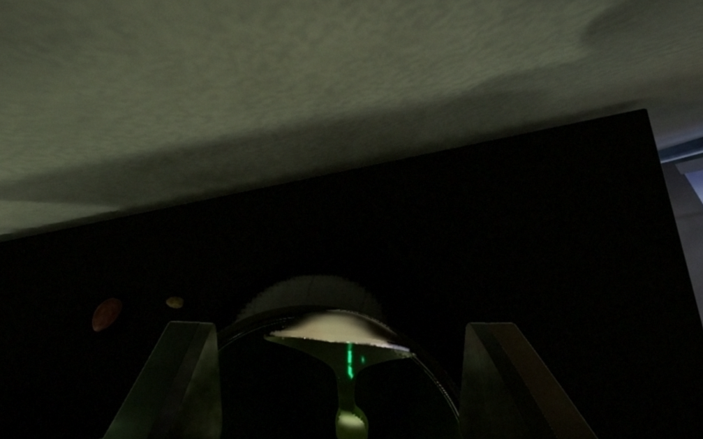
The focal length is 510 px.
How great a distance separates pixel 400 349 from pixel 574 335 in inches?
6.67

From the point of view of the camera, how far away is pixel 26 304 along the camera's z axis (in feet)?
0.817

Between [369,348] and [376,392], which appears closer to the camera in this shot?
[369,348]

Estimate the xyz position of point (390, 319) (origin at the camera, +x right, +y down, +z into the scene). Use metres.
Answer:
(0.010, 0.027, 0.137)

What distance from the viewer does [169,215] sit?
0.247 metres

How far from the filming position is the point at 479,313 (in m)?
0.238

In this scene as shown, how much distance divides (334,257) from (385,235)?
26 millimetres

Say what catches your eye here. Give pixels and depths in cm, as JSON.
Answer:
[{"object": "silver spoon", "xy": [321, 334], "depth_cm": 8.8}, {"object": "almond", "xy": [113, 304], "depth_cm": 24.0}]

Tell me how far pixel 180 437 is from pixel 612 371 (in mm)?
223

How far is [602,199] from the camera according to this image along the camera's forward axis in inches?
9.34

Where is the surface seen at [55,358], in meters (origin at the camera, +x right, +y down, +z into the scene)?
(-0.147, 0.069, 0.247)

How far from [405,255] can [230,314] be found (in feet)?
0.371

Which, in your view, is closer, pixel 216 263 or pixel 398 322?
pixel 398 322

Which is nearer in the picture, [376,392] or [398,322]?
[398,322]

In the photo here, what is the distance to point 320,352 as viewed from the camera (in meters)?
0.135

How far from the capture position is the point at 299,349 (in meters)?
0.131

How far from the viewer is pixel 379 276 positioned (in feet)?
0.566

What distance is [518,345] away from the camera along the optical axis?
7.8cm
